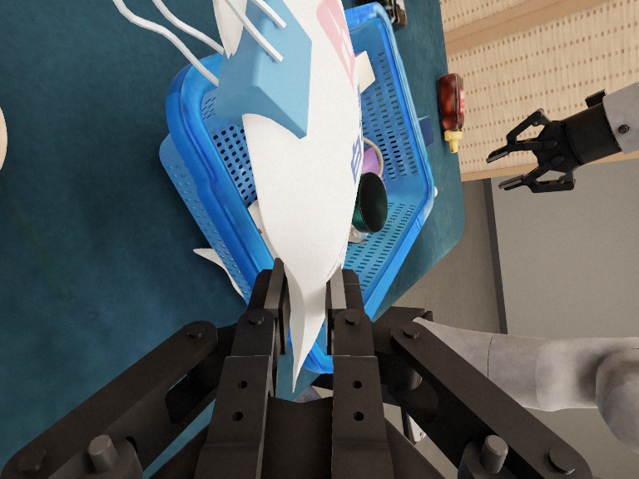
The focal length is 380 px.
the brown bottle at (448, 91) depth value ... 0.861 metres
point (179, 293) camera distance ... 0.328 metres
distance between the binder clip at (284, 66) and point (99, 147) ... 0.253 metres
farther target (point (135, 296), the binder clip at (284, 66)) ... point (135, 296)
